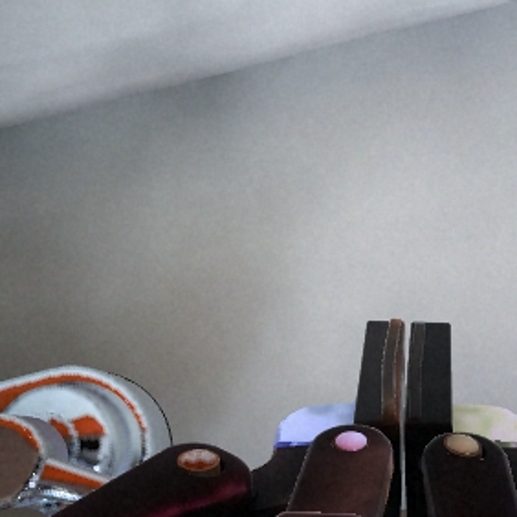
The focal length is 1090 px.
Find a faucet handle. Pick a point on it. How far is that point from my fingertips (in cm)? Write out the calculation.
Where the fingertips would meet: at (404, 368), depth ≈ 19.8 cm
Faucet handle: at (10, 477), depth ≈ 20.8 cm
Ahead = object depth - fingertip depth = 20.8 - 19.8 = 1.0 cm
Right of the fingertips ≈ -7.5 cm
Down from the fingertips ≈ 2.1 cm
Straight-line distance = sqrt(ahead^2 + right^2 + down^2) = sqrt(1.0^2 + (-7.5)^2 + 2.1^2) = 7.9 cm
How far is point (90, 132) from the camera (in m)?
0.29
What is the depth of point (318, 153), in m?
0.29
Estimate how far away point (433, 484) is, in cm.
14.5
